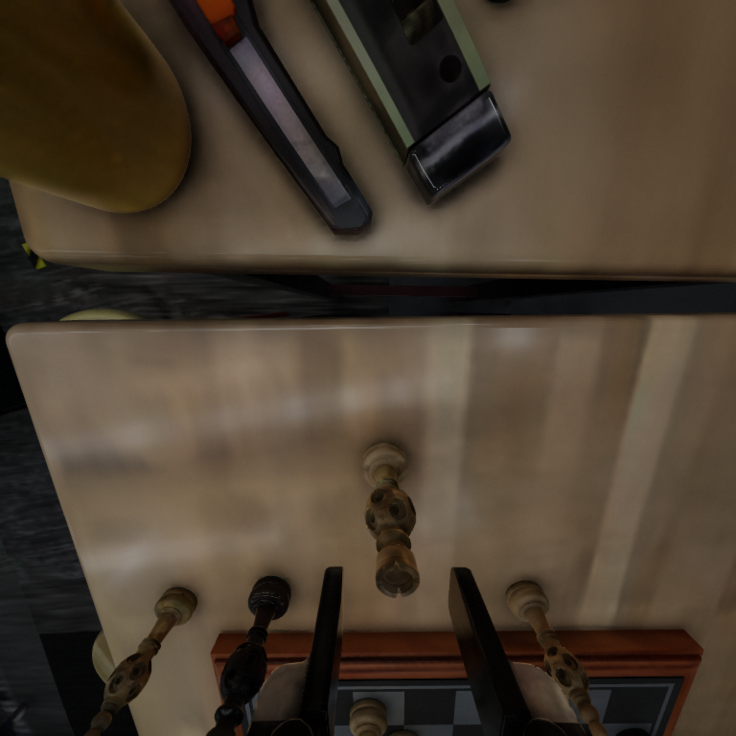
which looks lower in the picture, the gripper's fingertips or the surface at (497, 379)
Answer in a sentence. The gripper's fingertips are lower in the picture.
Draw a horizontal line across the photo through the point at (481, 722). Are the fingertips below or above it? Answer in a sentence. In the photo, the fingertips are above the point at (481, 722).
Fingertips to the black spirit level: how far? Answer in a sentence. Measured at the fingertips, my distance to the black spirit level is 202 mm.
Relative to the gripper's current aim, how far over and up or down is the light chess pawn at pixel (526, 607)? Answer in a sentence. Aligning the claw with the light chess pawn at pixel (526, 607) in the gripper's frame takes 103 mm right and 105 mm down.
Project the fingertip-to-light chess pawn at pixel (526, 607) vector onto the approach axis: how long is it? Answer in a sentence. Moving straight along its axis, the tool tip reaches the level of the light chess pawn at pixel (526, 607) after 61 mm.
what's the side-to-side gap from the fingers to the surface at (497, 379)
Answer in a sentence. With respect to the gripper tips, the lateral displacement of the surface at (497, 379) is 69 mm right.
